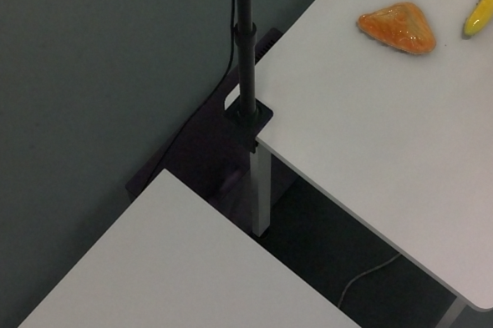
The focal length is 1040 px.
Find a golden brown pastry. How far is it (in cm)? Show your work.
Position in the image: (408, 22)
Edges: (376, 11), (436, 41)
Apparent size = √((436 - 376)² + (41 - 11)²) = 67 px
Real size ≈ 12.5 cm
Depth = focal length · real size / apparent size = 1040 · 12.5 / 67 = 194.0 cm
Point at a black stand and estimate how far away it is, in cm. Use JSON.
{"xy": [262, 114], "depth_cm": 190.2}
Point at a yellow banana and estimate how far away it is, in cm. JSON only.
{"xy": [481, 18], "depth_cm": 194.7}
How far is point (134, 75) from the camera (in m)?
2.835
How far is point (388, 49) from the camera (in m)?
1.961
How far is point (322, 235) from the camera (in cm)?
263.5
